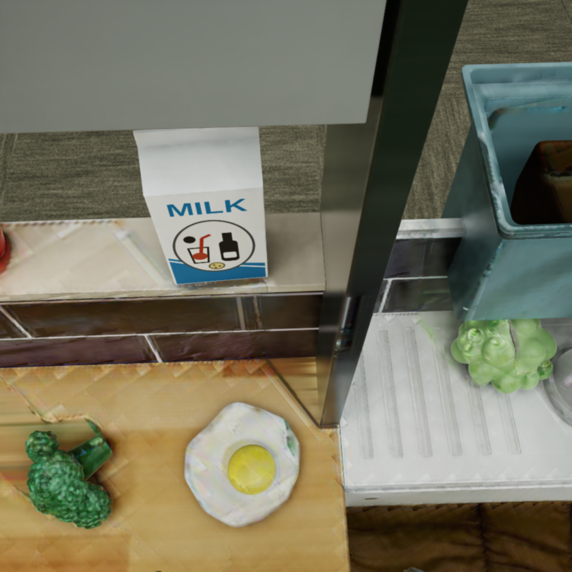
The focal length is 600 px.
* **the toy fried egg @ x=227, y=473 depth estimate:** 363 mm
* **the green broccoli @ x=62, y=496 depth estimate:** 331 mm
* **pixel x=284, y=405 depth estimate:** 389 mm
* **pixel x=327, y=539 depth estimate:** 352 mm
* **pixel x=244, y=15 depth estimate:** 112 mm
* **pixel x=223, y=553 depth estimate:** 348 mm
